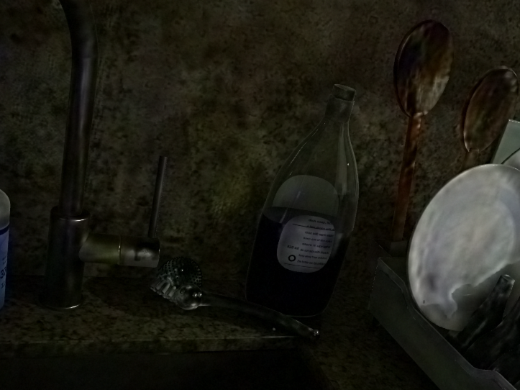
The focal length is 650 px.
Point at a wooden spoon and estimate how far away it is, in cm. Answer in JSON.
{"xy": [478, 131], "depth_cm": 79.0}
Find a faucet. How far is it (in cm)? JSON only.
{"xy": [62, 270], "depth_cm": 66.7}
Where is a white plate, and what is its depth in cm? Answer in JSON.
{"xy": [490, 234], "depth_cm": 76.6}
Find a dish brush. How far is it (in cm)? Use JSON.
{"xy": [175, 271], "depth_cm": 71.8}
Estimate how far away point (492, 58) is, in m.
0.838
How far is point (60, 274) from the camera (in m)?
0.669
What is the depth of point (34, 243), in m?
0.715
